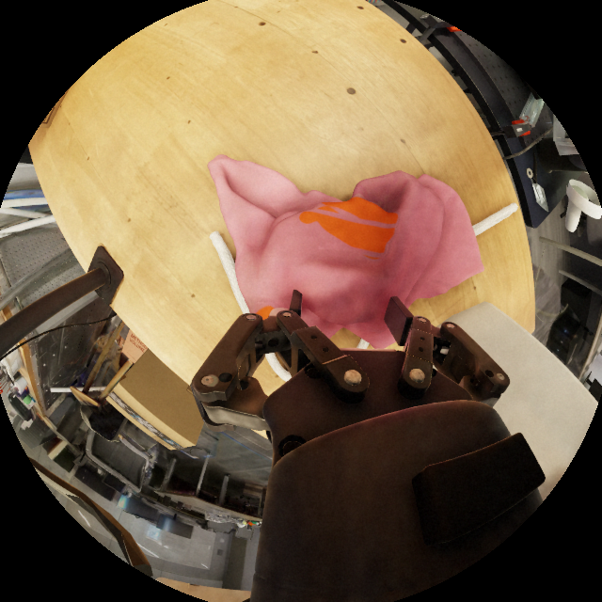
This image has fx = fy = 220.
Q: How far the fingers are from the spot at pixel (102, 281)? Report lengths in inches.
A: It's 12.9 inches.
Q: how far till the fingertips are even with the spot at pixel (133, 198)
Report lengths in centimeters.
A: 6.9 centimeters in the pointing direction.
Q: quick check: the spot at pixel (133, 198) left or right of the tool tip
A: My answer: left.
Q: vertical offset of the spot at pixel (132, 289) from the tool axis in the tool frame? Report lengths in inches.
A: Move 0.7 inches down.
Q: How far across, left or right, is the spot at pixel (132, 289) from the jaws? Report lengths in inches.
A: 11.0 inches to the left, more or less.
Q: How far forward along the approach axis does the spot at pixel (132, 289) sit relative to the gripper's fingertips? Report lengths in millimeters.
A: About 66 millimeters, forward only.
